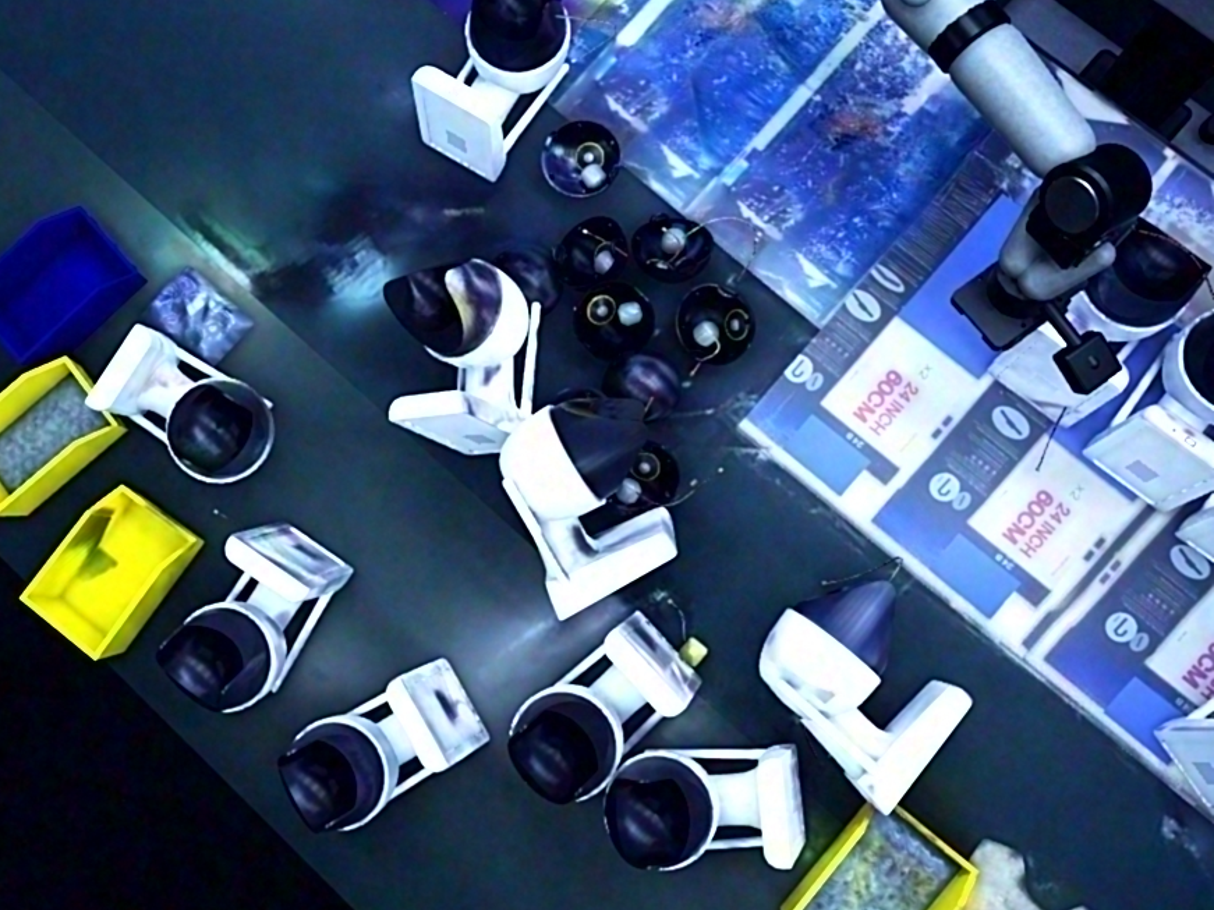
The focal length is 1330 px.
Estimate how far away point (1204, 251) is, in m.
1.43
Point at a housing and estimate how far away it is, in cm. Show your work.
Location: (562, 470)
Endpoints: (557, 405), (630, 580)
Size in pixels = sqrt((630 - 557)^2 + (580 - 405)^2) = 190 px
Actual size: about 19.3 cm
Depth = focal length * actual size / size in pixels = 1330 * 19.3 / 190 = 135.1 cm
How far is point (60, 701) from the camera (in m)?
2.29
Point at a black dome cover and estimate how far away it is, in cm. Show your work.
Location: (701, 307)
Endpoints: (715, 282), (715, 365)
Size in pixels = 365 - 282 = 83 px
Actual size: about 9.2 cm
Depth = focal length * actual size / size in pixels = 1330 * 9.2 / 83 = 147.4 cm
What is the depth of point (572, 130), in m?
1.51
